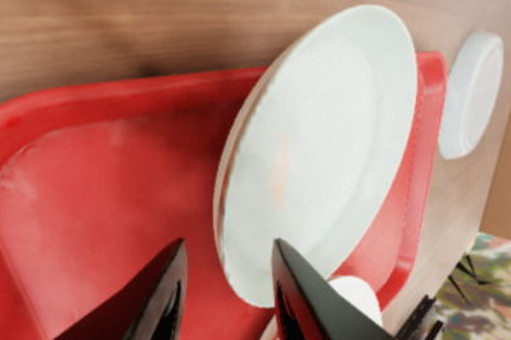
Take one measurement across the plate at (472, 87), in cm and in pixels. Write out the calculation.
Physical span ≈ 16.6 cm
Endpoints: (461, 156), (482, 28)
Span in the image = sqrt((482 - 461)^2 + (156 - 28)^2) = 130 px
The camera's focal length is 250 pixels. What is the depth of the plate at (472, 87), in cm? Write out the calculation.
Distance = focal length * physical span / span in the image = 250 * 16.6 / 130 = 31.9 cm
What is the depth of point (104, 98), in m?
0.087
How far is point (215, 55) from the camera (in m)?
0.129
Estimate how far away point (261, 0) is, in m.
0.137
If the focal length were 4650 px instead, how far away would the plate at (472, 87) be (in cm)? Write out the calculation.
Distance = focal length * physical span / span in the image = 4650 * 16.6 / 130 = 593.8 cm
